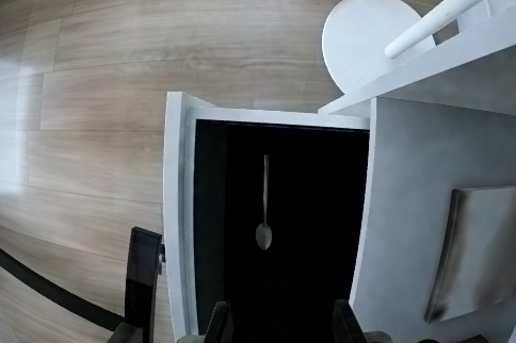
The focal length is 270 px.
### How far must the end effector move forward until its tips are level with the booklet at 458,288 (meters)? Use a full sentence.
Ignoring sideways offset, the booklet at 458,288 is ahead of the fingertips along the approach axis by 0.095 meters.

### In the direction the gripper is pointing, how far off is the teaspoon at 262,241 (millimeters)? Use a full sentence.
The teaspoon at 262,241 lies ahead of the gripper tips, along the gripper axis, by 330 millimeters.

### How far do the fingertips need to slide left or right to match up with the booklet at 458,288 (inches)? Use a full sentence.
To line the gripper up with the booklet at 458,288, it needs to move 7.9 inches right.

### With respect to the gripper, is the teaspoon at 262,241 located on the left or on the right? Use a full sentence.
Relative to the gripper, the teaspoon at 262,241 is on the left.

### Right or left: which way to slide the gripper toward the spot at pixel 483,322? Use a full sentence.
With the gripper as reference, the spot at pixel 483,322 sits to the right.

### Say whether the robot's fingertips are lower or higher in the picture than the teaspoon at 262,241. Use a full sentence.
In the picture, the robot's fingertips appear lower than the teaspoon at 262,241.

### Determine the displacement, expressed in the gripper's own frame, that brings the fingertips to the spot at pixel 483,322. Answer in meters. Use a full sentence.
The fingertips will meet the spot at pixel 483,322 after a gripper-frame move of 0.284 meters right, 0.165 meters down and 0.107 meters forward.

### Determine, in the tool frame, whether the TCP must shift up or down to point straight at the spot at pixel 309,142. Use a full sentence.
To aim directly at the spot at pixel 309,142, the end effector must shift, in its own frame, up.

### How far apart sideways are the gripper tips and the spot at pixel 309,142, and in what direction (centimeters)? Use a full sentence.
The arm's lateral step to align the jaws with the spot at pixel 309,142 is 5.8 centimeters right.

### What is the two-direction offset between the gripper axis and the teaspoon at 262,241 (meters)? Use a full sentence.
The alignment correction needed for the teaspoon at 262,241 in the tool frame is 0.021 meters left and 0.096 meters down.

